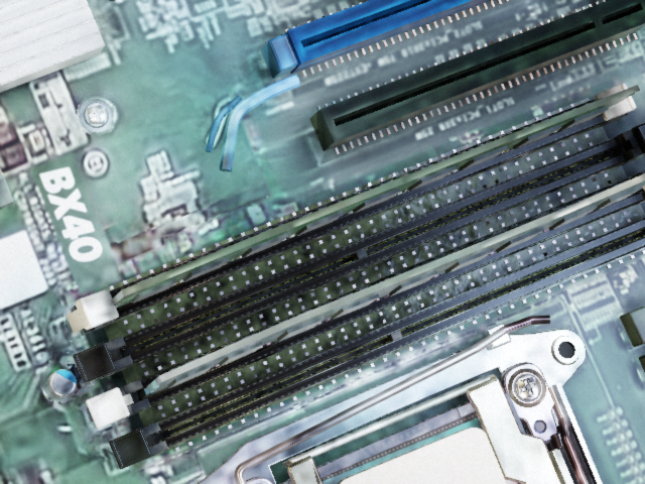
Work out how far the green ram stick located at (549, 222) is from the camera's viewpoint. In meters, please. Return JSON. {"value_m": 0.536}
Depth to pixel (162, 226), please. In meters, please. Return JSON. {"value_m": 0.543}
Quick one: depth of pixel (553, 231)? In meters, please. Return JSON. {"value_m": 0.559}
Give an estimate of the distance between pixel (85, 210) and the green ram stick located at (549, 222). In meters, please. Return JSON. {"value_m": 0.109}
What distance is pixel (277, 337) from the camera at? In meters, please. Return JSON. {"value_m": 0.531}
Compute the depth of pixel (421, 172) in camera coordinates. In meters, please. Return JSON. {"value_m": 0.525}
